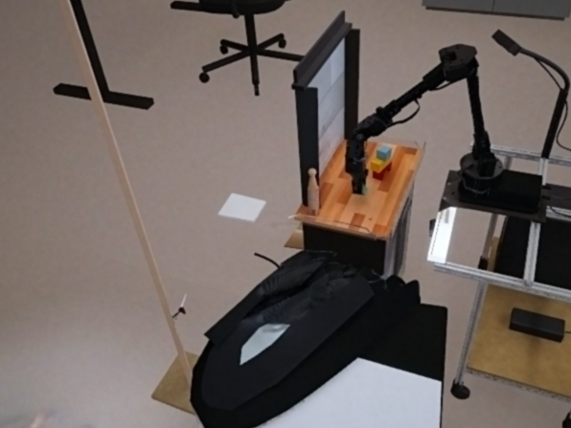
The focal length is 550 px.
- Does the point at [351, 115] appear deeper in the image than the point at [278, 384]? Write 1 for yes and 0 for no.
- 1
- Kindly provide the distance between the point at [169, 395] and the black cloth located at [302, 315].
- Estimated: 2.3 ft.
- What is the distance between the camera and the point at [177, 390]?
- Approximately 5.5 ft.
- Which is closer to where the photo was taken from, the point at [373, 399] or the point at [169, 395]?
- The point at [373, 399] is closer to the camera.
